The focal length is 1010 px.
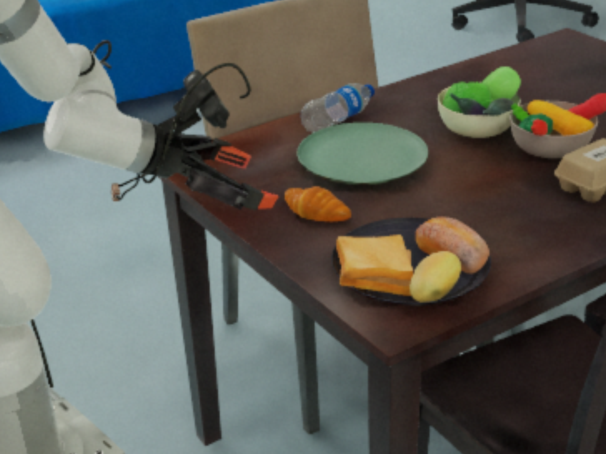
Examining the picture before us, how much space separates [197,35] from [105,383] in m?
0.942

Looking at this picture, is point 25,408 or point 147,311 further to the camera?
point 147,311

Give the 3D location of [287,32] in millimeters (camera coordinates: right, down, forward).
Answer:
(-41, -505, 2614)

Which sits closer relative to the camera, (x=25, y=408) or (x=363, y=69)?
(x=25, y=408)

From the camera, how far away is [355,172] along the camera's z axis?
1.997m

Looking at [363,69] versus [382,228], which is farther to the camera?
[363,69]

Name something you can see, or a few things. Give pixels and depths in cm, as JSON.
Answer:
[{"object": "empty green plate", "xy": [332, 160], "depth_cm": 204.2}, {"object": "sliced toast bread", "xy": [373, 255], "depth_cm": 164.6}, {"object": "red toy vegetable", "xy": [601, 103], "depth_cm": 200.2}, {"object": "croissant", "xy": [318, 198], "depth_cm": 183.8}, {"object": "beige box-shaped container", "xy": [596, 165], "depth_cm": 184.4}]

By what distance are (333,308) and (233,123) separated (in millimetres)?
1070

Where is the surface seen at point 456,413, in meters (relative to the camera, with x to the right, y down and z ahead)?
(0.284, 0.345, 1.875)

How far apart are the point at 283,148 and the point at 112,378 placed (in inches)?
36.33

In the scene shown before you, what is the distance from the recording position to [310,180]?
1.986 metres

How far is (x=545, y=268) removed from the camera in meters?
1.692

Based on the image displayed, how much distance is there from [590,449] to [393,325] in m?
0.354

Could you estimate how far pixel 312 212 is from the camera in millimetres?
1836

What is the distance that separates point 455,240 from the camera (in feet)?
5.448

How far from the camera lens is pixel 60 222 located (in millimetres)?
3388

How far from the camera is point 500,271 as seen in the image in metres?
1.688

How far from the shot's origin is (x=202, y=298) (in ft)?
7.283
